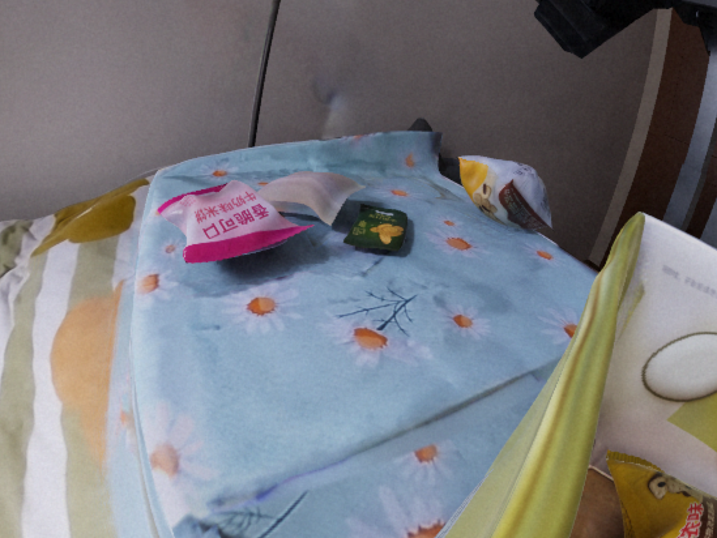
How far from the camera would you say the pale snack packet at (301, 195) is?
33.2 cm

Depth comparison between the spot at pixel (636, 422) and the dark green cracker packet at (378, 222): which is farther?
the dark green cracker packet at (378, 222)

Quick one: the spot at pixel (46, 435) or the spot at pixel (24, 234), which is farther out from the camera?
the spot at pixel (24, 234)

